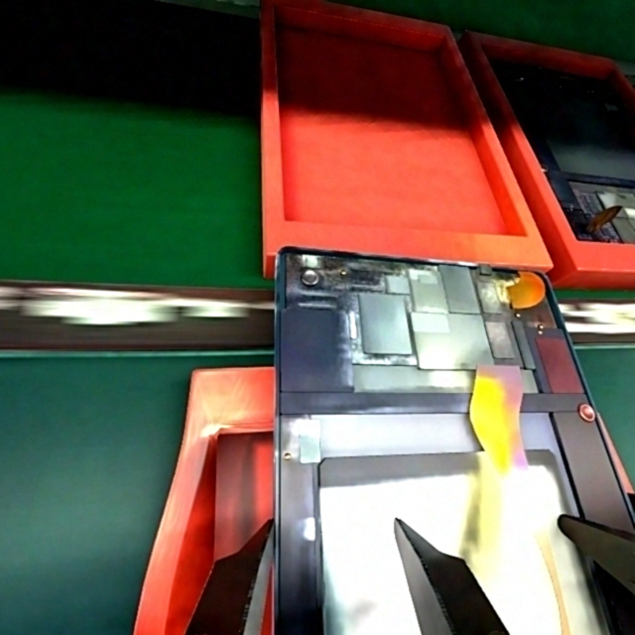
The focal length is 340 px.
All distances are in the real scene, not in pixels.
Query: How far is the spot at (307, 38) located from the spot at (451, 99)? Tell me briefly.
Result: Close to 6.3 in.
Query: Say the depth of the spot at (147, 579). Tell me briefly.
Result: Somewhere near 5.3 in.
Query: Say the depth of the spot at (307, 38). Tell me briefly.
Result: The depth is 13.8 in.
